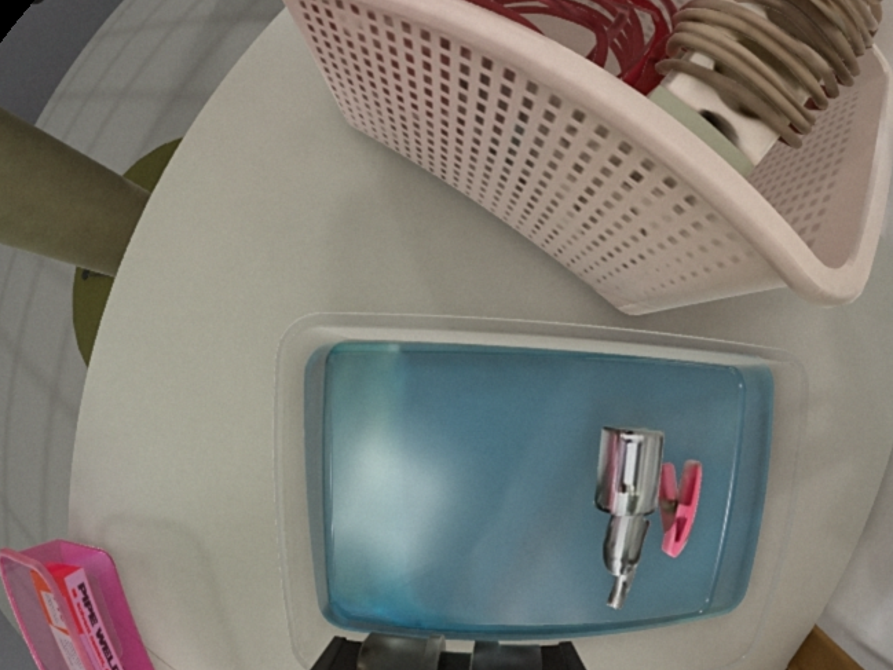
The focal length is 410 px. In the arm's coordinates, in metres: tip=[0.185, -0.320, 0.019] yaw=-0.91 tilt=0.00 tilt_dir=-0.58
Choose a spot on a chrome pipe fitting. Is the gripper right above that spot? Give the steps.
Chrome pipe fitting: at (630, 482)
Where the gripper would land: (459, 573)
Error right in the picture ≈ 0.078 m
Error up in the picture ≈ 0.057 m
Picture right, in the arm's axes = (cos(yaw), sin(yaw)) = (cos(-0.91), sin(-0.91)) = (0.614, -0.790)
Picture up, in the arm's axes = (-sin(yaw), cos(yaw)) = (0.790, 0.614)
Move = error right * picture right + error up * picture up = 0.078 * (0.614, -0.790) + 0.057 * (0.790, 0.614) = (0.093, -0.027) m
Goal = tip + move = (0.185, -0.320) + (0.093, -0.027) = (0.278, -0.347) m
Length of the move = sqrt(0.093^2 + (-0.027)^2) = 0.097 m
Lined up (within 0.02 m)? 0.097 >= 0.02, so no
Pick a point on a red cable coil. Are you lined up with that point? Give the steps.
Red cable coil: at (632, 51)
Where the gripper would land: (459, 573)
Error right in the picture ≈ 0.103 m
Error up in the picture ≈ 0.301 m
Picture right, in the arm's axes = (cos(yaw), sin(yaw)) = (cos(-0.91), sin(-0.91)) = (0.614, -0.790)
Picture up, in the arm's axes = (-sin(yaw), cos(yaw)) = (0.790, 0.614)
Move = error right * picture right + error up * picture up = 0.103 * (0.614, -0.790) + 0.301 * (0.790, 0.614) = (0.301, 0.103) m
Goal = tip + move = (0.185, -0.320) + (0.301, 0.103) = (0.486, -0.217) m
Length of the move = sqrt(0.301^2 + 0.103^2) = 0.318 m
Lined up (within 0.02 m)? 0.318 >= 0.02, so no
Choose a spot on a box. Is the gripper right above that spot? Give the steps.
Box: at (121, 669)
Where the gripper would land: (459, 573)
Error right in the picture ≈ -0.260 m
Error up in the picture ≈ -0.113 m
Picture right, in the arm's axes = (cos(yaw), sin(yaw)) = (cos(-0.91), sin(-0.91)) = (0.614, -0.790)
Picture up, in the arm's axes = (-sin(yaw), cos(yaw)) = (0.790, 0.614)
Move = error right * picture right + error up * picture up = -0.260 * (0.614, -0.790) + (-0.113) * (0.790, 0.614) = (-0.249, 0.136) m
Goal = tip + move = (0.185, -0.320) + (-0.249, 0.136) = (-0.064, -0.184) m
Length of the move = sqrt((-0.249)^2 + 0.136^2) = 0.284 m
Lined up (within 0.02 m)? 0.284 >= 0.02, so no
